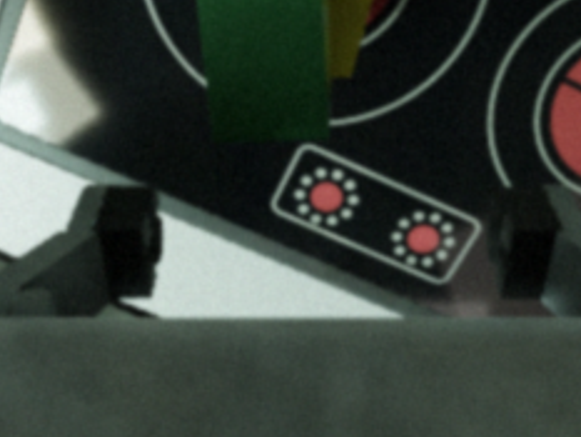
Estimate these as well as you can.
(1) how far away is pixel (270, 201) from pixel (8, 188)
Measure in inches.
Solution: 3.6
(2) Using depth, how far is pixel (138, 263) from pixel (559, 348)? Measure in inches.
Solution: 3.2
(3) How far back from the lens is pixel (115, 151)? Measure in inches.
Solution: 10.3
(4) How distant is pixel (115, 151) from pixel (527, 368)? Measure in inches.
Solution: 7.2
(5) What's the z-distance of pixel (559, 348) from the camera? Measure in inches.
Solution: 4.4
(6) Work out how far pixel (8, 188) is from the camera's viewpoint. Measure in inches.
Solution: 10.8
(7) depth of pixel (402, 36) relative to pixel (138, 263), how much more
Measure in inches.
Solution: 3.2
